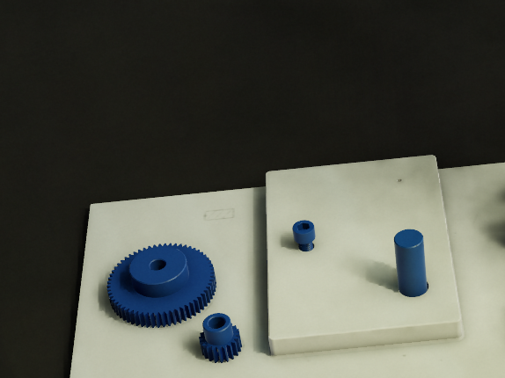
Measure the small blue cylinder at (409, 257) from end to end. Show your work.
Actual span ≈ 3.9 cm
Endpoints: (407, 229), (413, 297)
Span in pixels = √((413 - 407)² + (297 - 229)²) = 68 px
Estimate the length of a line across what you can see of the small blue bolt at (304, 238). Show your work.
Actual span ≈ 1.8 cm
Endpoints: (302, 220), (306, 251)
Span in pixels = √((306 - 302)² + (251 - 220)²) = 31 px
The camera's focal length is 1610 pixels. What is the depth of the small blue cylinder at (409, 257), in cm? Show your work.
Distance from the camera = focal length · actual span / span in pixels = 1610 · 3.9 / 68 = 92.3 cm
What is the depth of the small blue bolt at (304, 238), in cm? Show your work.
Distance from the camera = focal length · actual span / span in pixels = 1610 · 1.8 / 31 = 93.5 cm
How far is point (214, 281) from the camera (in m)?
0.926
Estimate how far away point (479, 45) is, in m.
1.115
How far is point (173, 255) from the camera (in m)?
0.927
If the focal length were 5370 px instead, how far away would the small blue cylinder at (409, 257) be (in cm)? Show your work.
Distance from the camera = focal length · actual span / span in pixels = 5370 · 3.9 / 68 = 308.0 cm
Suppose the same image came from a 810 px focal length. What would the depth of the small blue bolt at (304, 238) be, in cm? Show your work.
Distance from the camera = focal length · actual span / span in pixels = 810 · 1.8 / 31 = 47.0 cm
